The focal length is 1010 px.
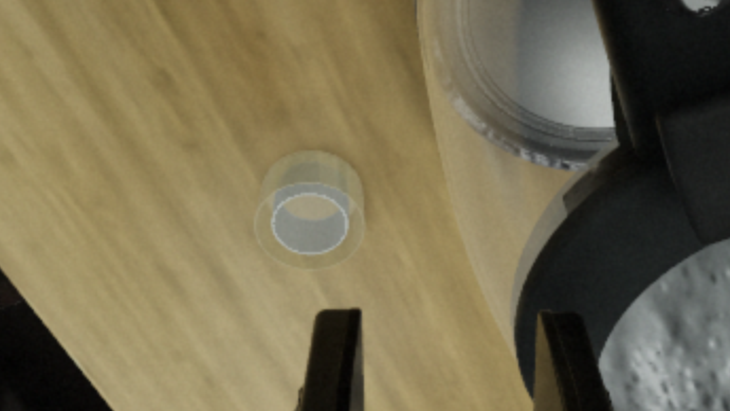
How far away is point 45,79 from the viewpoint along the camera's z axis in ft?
1.475

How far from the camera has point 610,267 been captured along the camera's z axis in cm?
21.0

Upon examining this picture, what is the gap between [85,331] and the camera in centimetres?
53.5

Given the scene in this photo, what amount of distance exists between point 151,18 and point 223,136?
0.064 metres

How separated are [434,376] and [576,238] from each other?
355 mm

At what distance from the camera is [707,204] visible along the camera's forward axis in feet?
0.646

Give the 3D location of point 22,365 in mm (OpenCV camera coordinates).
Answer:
(-305, 142, 927)

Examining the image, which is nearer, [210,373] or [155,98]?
[155,98]

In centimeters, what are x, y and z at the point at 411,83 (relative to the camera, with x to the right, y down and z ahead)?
(2.1, -5.5, 45.1)

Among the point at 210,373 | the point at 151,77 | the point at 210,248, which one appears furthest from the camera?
the point at 210,373

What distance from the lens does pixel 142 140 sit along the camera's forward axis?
1.535 feet

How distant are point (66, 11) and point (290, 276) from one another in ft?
0.555

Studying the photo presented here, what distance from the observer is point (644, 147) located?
0.661 feet

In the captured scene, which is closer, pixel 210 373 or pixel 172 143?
pixel 172 143

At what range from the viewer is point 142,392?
1.843 ft

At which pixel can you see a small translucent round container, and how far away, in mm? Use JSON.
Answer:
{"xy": [329, 219], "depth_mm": 489}

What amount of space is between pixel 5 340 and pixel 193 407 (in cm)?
40.6

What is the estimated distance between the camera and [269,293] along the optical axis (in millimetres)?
521
